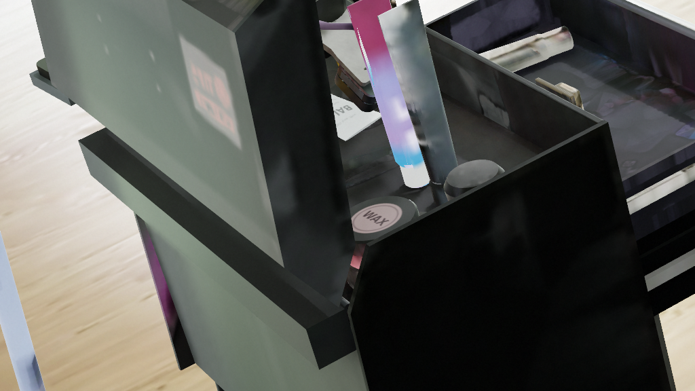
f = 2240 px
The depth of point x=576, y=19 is 2.02 m.
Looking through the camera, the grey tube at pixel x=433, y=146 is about 1.66 m away.
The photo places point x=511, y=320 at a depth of 1.63 m.
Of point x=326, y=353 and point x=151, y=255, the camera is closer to point x=326, y=353.
